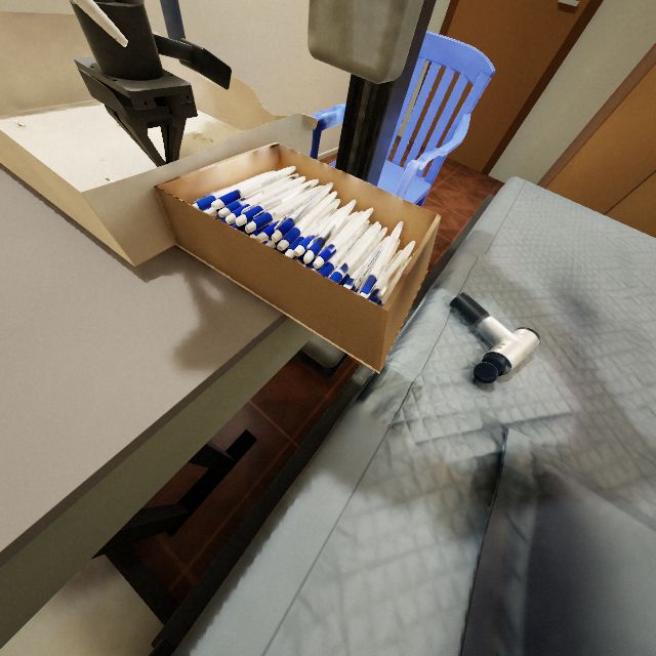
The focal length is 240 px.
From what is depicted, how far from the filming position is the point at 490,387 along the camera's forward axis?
535 millimetres

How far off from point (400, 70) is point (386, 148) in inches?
8.57

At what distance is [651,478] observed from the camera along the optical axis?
1.576ft

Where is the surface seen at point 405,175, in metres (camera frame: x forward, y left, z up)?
(0.802, -0.255, 0.502)

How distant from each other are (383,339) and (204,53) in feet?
1.217

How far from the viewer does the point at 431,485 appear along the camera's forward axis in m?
0.410

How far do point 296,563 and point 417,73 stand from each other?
5.160ft

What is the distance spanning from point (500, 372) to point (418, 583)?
39.9 cm

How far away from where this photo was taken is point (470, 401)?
0.509 metres

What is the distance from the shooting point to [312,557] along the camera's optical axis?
0.339 metres

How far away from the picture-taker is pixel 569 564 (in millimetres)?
318

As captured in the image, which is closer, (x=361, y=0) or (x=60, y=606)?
(x=361, y=0)

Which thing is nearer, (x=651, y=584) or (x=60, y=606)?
(x=651, y=584)

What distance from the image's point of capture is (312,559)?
1.108 ft

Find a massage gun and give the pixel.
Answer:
(502, 350)

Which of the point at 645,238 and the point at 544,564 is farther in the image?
the point at 645,238

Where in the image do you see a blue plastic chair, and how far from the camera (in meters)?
(457, 56), 0.912 meters

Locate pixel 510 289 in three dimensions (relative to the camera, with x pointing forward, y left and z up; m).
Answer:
(0.739, -0.556, 0.117)

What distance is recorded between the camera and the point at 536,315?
0.695 metres

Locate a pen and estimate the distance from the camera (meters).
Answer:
(332, 228), 0.253 meters
